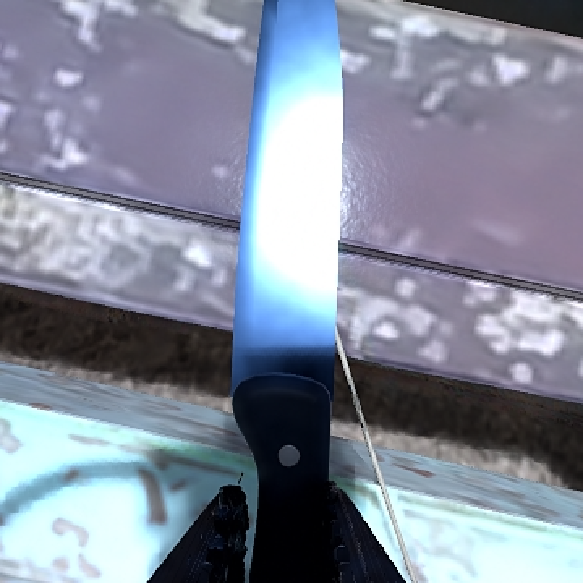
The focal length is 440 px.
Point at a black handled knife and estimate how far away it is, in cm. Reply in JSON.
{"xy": [306, 104], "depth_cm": 9.7}
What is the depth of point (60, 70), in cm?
14.8
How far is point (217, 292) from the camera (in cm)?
15.6
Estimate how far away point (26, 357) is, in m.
0.58
